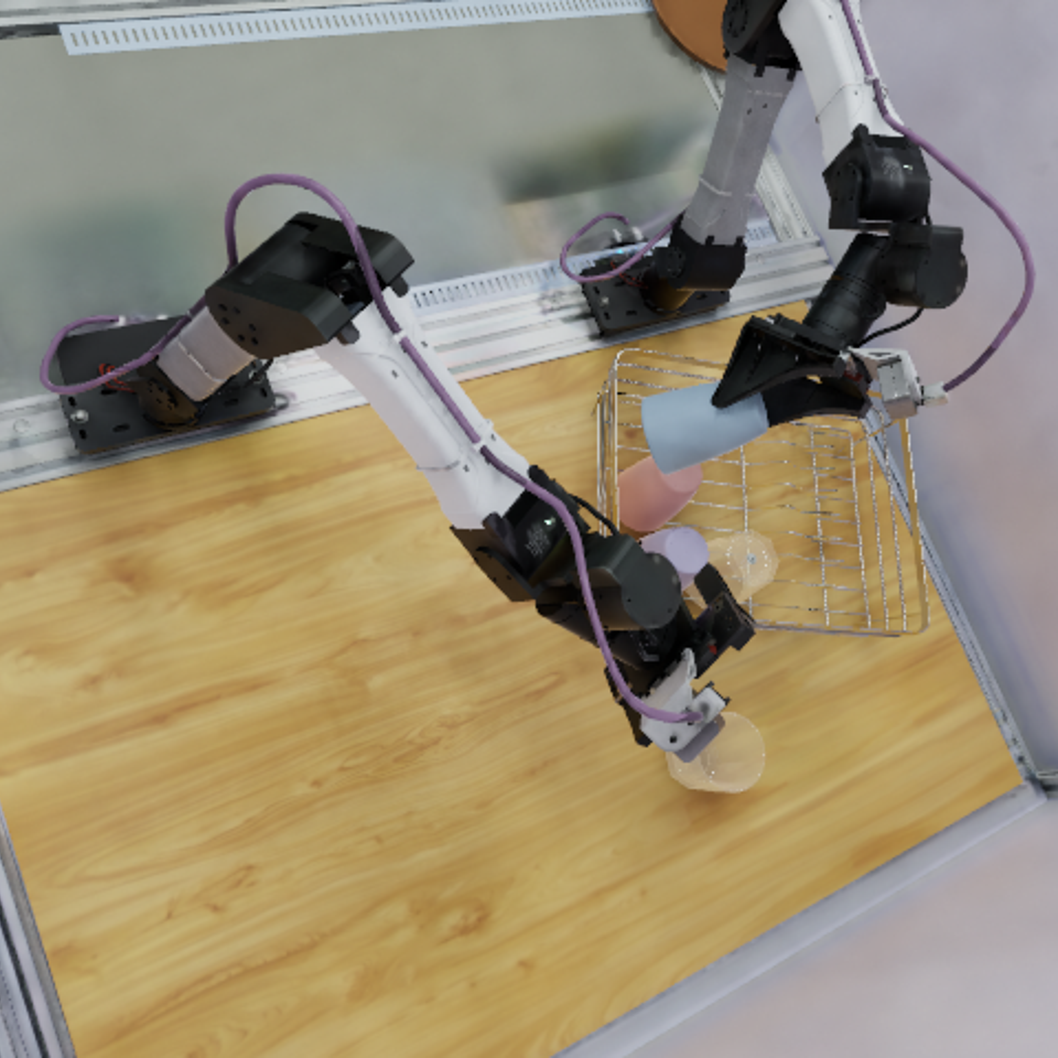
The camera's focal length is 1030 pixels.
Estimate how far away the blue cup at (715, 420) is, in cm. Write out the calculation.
Actual span ≈ 11.6 cm
Opposite edges: (646, 438), (764, 408)
Apparent span = √((764 − 646)² + (438 − 408)²) = 122 px
Distance = focal length × actual span / apparent span = 1030 × 11.6 / 122 = 97.9 cm
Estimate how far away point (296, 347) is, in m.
0.694
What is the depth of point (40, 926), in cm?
90.5
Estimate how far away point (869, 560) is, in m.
1.348
